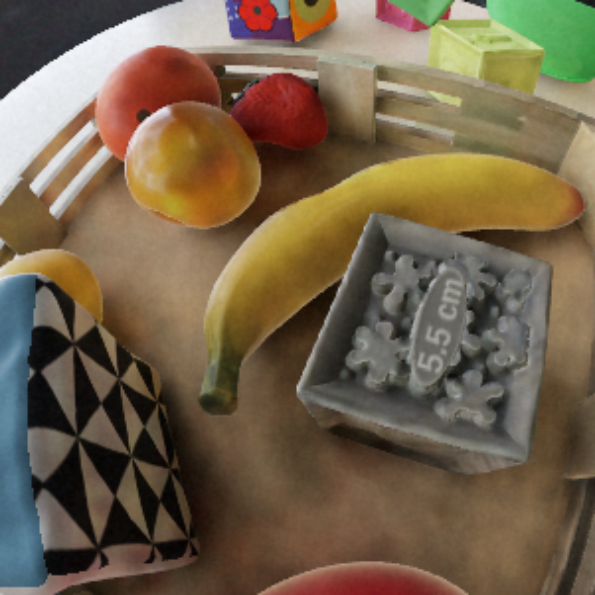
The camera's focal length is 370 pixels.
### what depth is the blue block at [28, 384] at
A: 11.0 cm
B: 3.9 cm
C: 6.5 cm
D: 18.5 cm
C: 6.5 cm

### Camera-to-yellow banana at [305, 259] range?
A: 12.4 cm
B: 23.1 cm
A: 12.4 cm

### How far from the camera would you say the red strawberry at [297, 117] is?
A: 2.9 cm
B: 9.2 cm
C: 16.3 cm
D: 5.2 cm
C: 16.3 cm

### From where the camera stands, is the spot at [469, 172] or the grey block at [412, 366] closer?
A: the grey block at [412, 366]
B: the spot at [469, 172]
A: the grey block at [412, 366]

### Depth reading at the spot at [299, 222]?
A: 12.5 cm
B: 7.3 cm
A: 12.5 cm

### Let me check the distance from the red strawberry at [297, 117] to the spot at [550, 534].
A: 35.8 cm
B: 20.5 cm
B: 20.5 cm

